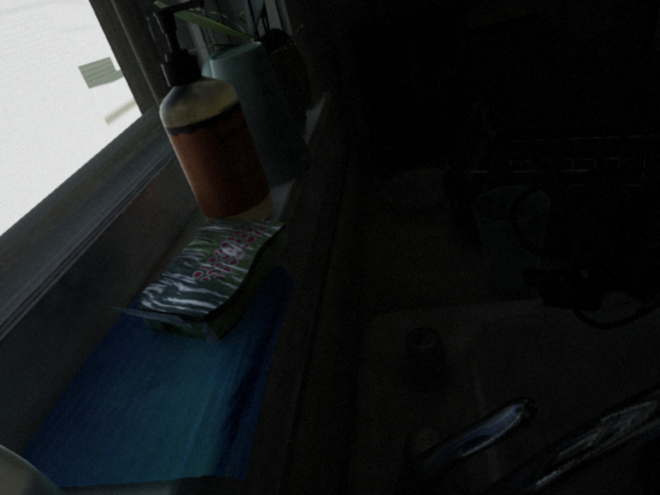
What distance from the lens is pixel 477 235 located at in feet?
2.457

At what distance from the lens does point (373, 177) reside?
1053 mm

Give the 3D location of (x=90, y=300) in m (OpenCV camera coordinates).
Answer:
(-0.168, 0.037, 0.318)

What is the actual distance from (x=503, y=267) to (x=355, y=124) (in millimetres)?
608

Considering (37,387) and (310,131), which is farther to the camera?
(310,131)

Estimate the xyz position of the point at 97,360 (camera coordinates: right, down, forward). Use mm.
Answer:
(-150, 73, 292)

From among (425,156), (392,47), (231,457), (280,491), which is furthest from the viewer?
(425,156)

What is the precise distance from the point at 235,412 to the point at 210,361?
0.043m

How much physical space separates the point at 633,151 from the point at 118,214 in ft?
2.767

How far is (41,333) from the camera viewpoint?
0.901ft

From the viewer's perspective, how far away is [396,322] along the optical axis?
62.7 centimetres

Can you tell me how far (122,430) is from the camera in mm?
246

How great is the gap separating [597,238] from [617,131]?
2.106ft

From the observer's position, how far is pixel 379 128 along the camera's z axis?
103.1 cm

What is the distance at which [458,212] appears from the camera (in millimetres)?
790

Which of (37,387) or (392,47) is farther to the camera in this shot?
(392,47)

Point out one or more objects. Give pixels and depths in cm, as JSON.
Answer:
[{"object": "orange soap bottle", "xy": [207, 140], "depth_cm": 36.1}, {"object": "dish rack", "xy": [456, 172], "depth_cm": 68.3}, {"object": "faucet handle", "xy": [512, 418], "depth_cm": 28.4}, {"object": "faucet spout", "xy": [542, 469], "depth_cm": 33.8}, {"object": "blue cloth", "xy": [147, 395], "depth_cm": 26.4}]

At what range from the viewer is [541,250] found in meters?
0.375
